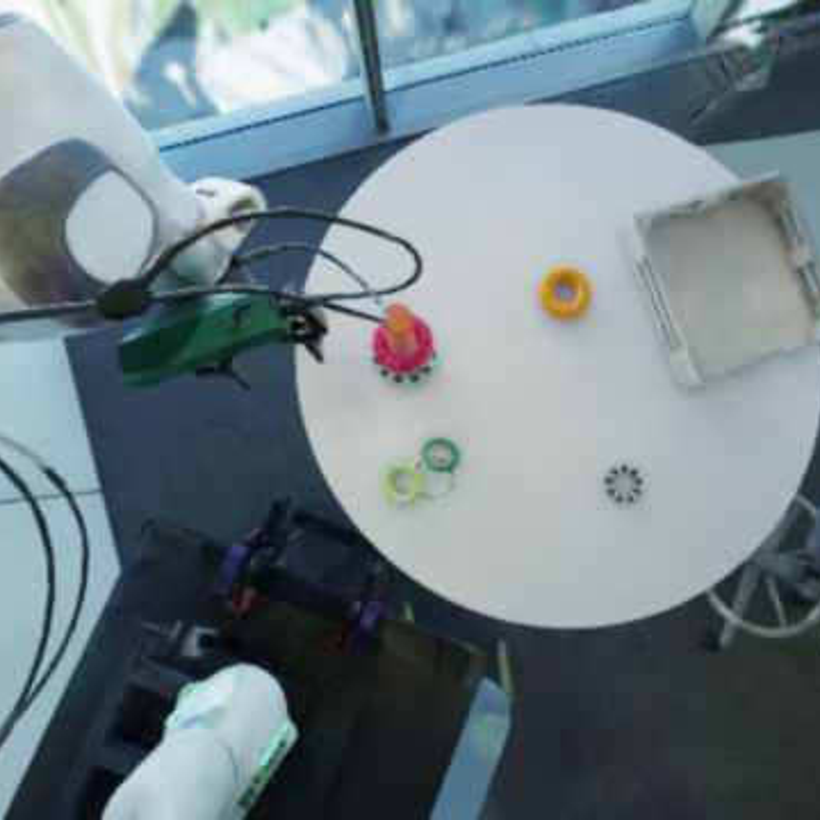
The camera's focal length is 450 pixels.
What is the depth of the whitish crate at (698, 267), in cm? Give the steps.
Real size ≈ 29.0 cm
Opposite edges: (649, 306), (817, 247)
Size in pixels = sqrt((817 - 649)^2 + (306 - 247)^2) = 178 px
Distance = focal length * real size / size in pixels = 450 * 29.0 / 178 = 73.3 cm
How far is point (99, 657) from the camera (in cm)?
73.7
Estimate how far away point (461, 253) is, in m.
0.78
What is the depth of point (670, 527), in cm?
74.8
